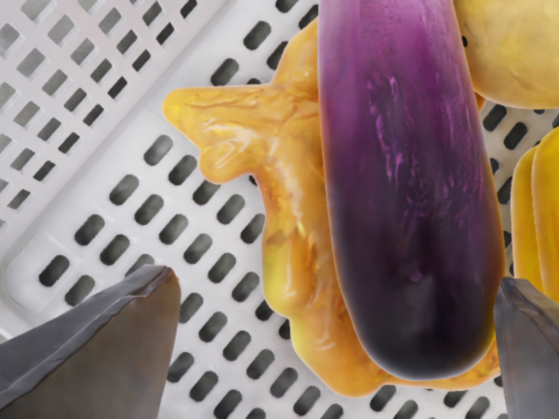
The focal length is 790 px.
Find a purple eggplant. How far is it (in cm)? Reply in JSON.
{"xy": [432, 168], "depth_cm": 19.1}
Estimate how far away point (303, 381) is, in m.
0.252
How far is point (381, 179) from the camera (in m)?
0.192
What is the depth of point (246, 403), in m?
0.248
